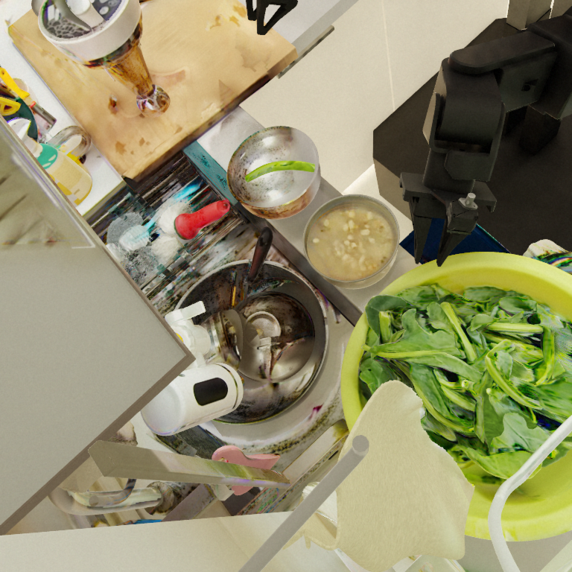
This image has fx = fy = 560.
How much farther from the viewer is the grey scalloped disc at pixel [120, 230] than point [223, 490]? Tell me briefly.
547 mm, approximately.

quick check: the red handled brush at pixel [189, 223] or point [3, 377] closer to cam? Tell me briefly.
Point [3, 377] is closer.

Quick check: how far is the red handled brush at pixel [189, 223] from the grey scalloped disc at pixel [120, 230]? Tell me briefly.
Estimated: 150 mm.

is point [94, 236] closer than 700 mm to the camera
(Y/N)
Y.

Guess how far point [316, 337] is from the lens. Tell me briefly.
Close to 1054 mm.

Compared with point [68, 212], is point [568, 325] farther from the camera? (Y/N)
Y.

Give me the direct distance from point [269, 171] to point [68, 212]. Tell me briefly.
Somewhere around 565 mm.

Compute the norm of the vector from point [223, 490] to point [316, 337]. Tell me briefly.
~548 mm

